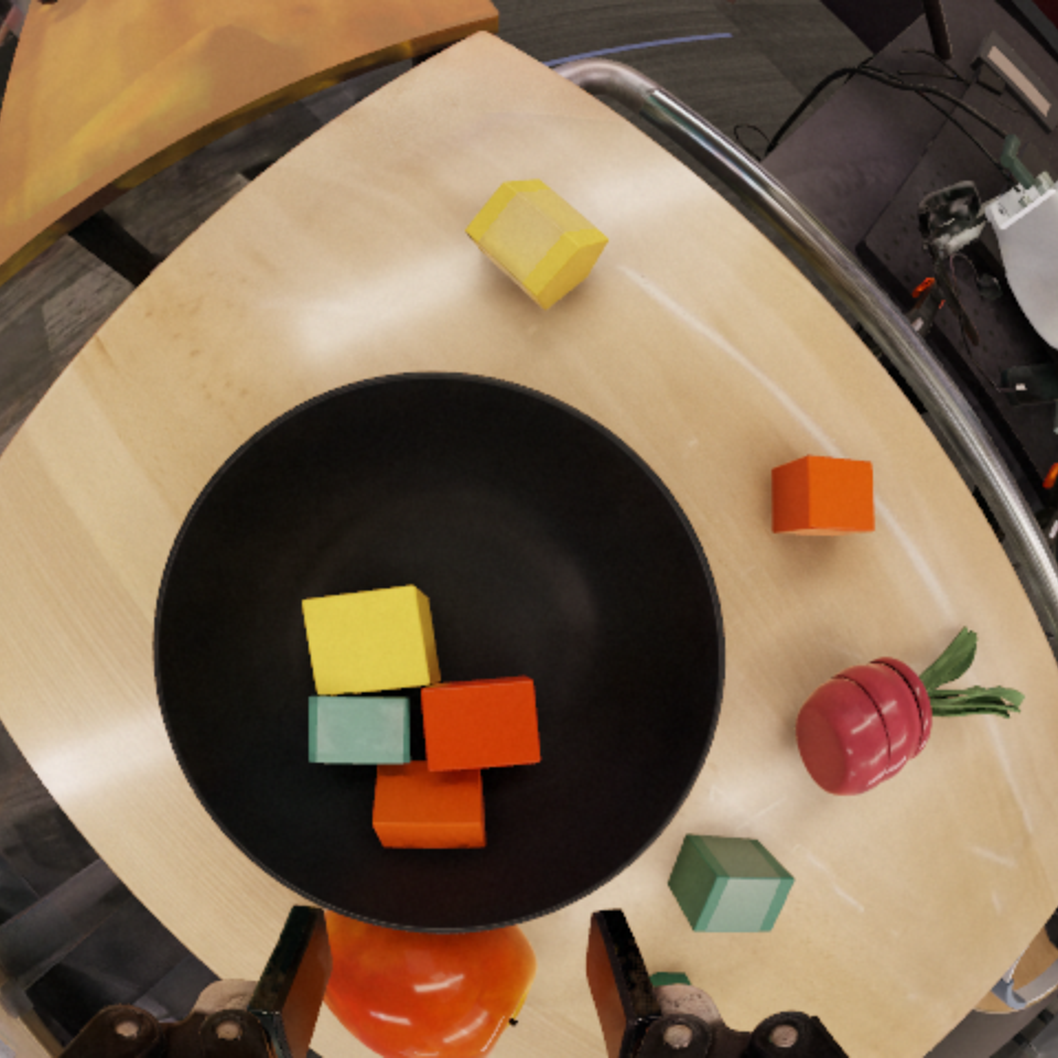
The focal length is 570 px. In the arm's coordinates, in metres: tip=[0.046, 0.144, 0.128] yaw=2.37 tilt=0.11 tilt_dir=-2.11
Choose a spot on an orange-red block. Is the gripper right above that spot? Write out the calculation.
Orange-red block: pixel (468, 728)
Where the gripper would land: (465, 832)
Error right in the image ≈ 0.001 m
Error up in the image ≈ 0.039 m
Image right, in the arm's axes = (cos(yaw), sin(yaw)) = (cos(2.37), sin(2.37)) = (-0.717, 0.697)
Image up, in the arm's axes = (-sin(yaw), cos(yaw)) = (-0.697, -0.717)
Move = error right × image right + error up × image up = 0.001 × (-0.717, 0.697) + 0.039 × (-0.697, -0.717) = (-0.028, -0.027) m
Goal = tip + move = (0.046, 0.144) + (-0.028, -0.027) = (0.018, 0.117) m
Distance to move = √((-0.028)² + (-0.027)²) = 0.039 m
Lined up (within 0.02 m)? 0.039 ≥ 0.02, so no
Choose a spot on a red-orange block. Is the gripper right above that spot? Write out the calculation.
Red-orange block: pixel (836, 508)
Where the gripper would land: (465, 832)
Error right in the image ≈ 0.139 m
Error up in the image ≈ 0.110 m
Image right, in the arm's axes = (cos(yaw), sin(yaw)) = (cos(2.37), sin(2.37)) = (-0.717, 0.697)
Image up, in the arm's axes = (-sin(yaw), cos(yaw)) = (-0.697, -0.717)
Move = error right × image right + error up × image up = 0.139 × (-0.717, 0.697) + 0.110 × (-0.697, -0.717) = (-0.176, 0.018) m
Goal = tip + move = (0.046, 0.144) + (-0.176, 0.018) = (-0.130, 0.162) m
Distance to move = √((-0.176)² + 0.018²) = 0.177 m
Lined up (within 0.02 m)? 0.177 ≥ 0.02, so no
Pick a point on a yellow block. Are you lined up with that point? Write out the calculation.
Yellow block: pixel (400, 638)
Where the gripper would land: (465, 832)
Error right in the image ≈ -0.022 m
Error up in the image ≈ 0.067 m
Image right, in the arm's axes = (cos(yaw), sin(yaw)) = (cos(2.37), sin(2.37)) = (-0.717, 0.697)
Image up, in the arm's axes = (-sin(yaw), cos(yaw)) = (-0.697, -0.717)
Move = error right × image right + error up × image up = -0.022 × (-0.717, 0.697) + 0.067 × (-0.697, -0.717) = (-0.031, -0.063) m
Goal = tip + move = (0.046, 0.144) + (-0.031, -0.063) = (0.015, 0.081) m
Distance to move = √((-0.031)² + (-0.063)²) = 0.070 m
Lined up (within 0.02 m)? 0.070 ≥ 0.02, so no
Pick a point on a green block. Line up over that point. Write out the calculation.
Green block: pixel (702, 889)
Where the gripper would land: (465, 832)
Error right in the image ≈ 0.090 m
Error up in the image ≈ -0.037 m
Image right, in the arm's axes = (cos(yaw), sin(yaw)) = (cos(2.37), sin(2.37)) = (-0.717, 0.697)
Image up, in the arm's axes = (-sin(yaw), cos(yaw)) = (-0.697, -0.717)
Move = error right × image right + error up × image up = 0.090 × (-0.717, 0.697) + (-0.037) × (-0.697, -0.717) = (-0.039, 0.089) m
Goal = tip + move = (0.046, 0.144) + (-0.039, 0.089) = (0.007, 0.233) m
Distance to move = √((-0.039)² + 0.089²) = 0.097 m
Lined up before the move (within 0.02 m)? 0.097 ≥ 0.02, so no
